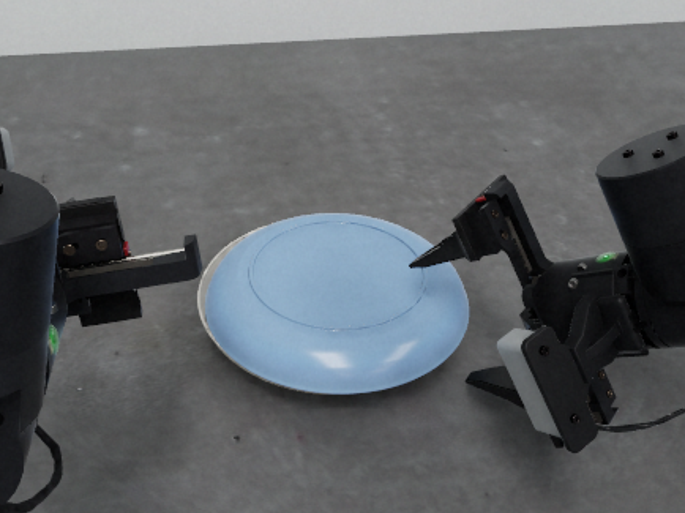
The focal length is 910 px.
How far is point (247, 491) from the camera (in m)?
0.572
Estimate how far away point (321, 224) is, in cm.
71.0
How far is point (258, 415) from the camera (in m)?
0.623
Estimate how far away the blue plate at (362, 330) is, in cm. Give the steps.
Physical span ≈ 18.9 cm
Edges: (205, 303), (468, 303)
Span in pixels = 468 − 205 = 263 px
Distance from the camera = focal length × physical span ÷ span in pixels = 910 × 18.9 ÷ 263 = 65.4 cm
